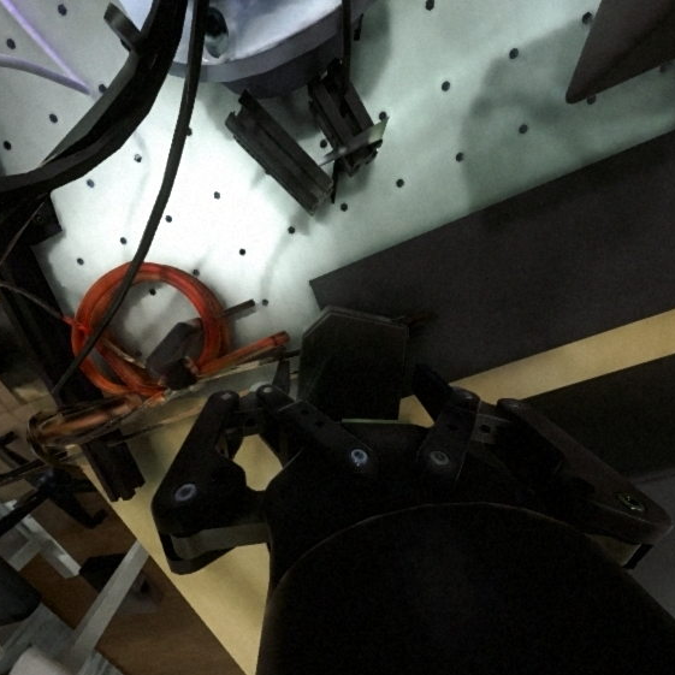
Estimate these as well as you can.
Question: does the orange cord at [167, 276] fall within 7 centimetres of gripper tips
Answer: No

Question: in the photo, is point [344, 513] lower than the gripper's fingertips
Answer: Yes

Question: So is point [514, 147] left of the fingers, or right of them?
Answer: right

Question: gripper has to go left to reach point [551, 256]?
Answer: No

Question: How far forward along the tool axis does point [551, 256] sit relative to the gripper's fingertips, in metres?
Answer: 0.017

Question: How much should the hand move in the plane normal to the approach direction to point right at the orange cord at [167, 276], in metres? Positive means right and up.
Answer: (-0.129, 0.065)

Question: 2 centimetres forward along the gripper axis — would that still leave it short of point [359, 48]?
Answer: Yes

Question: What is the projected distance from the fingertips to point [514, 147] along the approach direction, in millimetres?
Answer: 30

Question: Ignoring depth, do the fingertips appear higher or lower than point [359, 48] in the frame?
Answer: Lower

